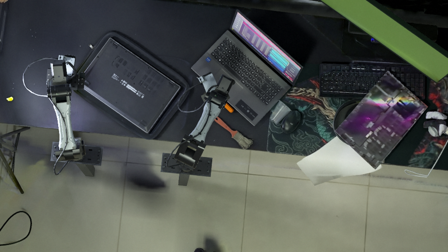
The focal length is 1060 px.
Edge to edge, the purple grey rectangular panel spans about 24 cm.
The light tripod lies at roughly 502 cm from the camera.
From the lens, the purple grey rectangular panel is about 445 cm away.
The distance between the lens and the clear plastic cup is 443 cm.
